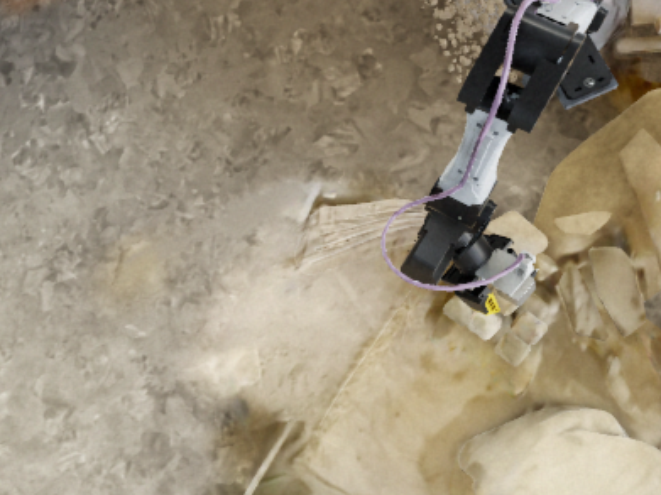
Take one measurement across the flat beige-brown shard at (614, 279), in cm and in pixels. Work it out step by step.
Real size: about 13.8 cm
Opposite edges: (607, 246), (628, 335)
Apparent size = sqrt((628 - 607)^2 + (335 - 246)^2) = 91 px
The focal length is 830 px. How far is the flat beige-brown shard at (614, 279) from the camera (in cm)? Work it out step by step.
Depth = focal length * real size / apparent size = 830 * 13.8 / 91 = 125.9 cm
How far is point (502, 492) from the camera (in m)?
1.157
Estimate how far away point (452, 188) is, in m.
1.069
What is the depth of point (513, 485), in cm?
115.2
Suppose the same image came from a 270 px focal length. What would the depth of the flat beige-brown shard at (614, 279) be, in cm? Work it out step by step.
Depth = focal length * real size / apparent size = 270 * 13.8 / 91 = 40.9 cm
